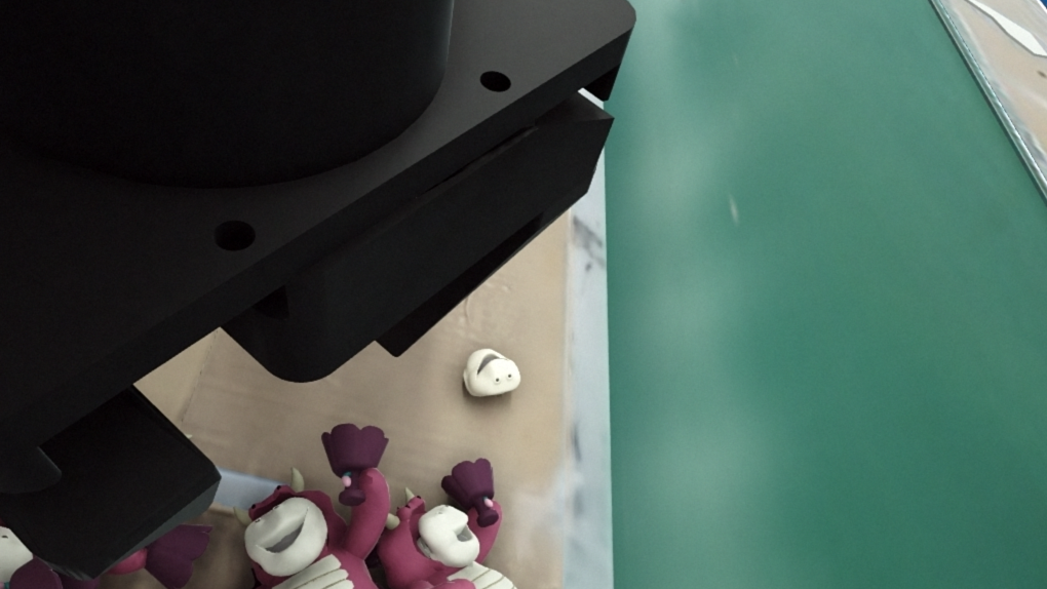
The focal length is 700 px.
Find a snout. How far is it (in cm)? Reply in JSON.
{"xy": [485, 367], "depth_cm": 32.3}
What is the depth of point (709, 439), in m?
0.39
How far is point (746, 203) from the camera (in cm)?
53.9
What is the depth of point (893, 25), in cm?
94.5
